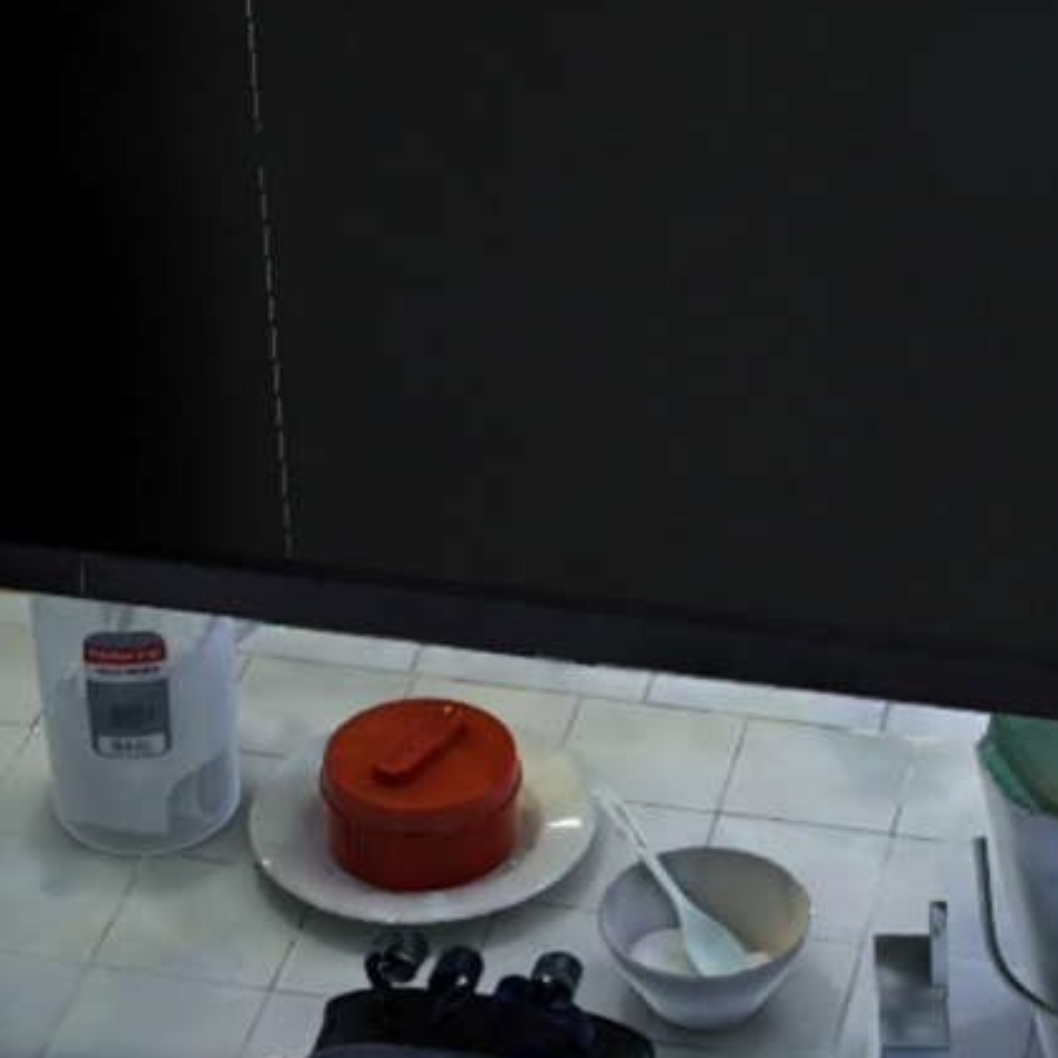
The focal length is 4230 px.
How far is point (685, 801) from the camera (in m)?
2.673
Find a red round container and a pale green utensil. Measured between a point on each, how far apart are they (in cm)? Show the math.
Red round container: at (395, 761), depth ≈ 256.6 cm
Pale green utensil: at (703, 940), depth ≈ 250.7 cm
Gap across the image ≈ 21.5 cm
Depth gap = 256.6 - 250.7 = 5.9 cm
Straight-line distance = √(gap across the image² + depth gap²) = √(21.5² + 5.9²) = 22.3 cm
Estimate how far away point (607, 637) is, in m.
2.001
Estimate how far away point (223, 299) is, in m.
1.941
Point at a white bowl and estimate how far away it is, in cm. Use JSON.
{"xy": [768, 902], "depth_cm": 252.9}
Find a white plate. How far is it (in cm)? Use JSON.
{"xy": [534, 869], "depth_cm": 257.2}
